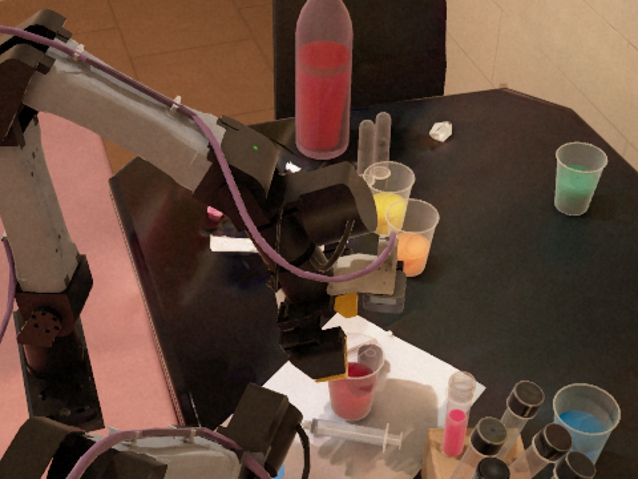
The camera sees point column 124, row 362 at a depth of 1.61 m.
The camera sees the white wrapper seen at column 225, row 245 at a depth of 1.42 m.
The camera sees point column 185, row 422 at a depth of 1.20 m.
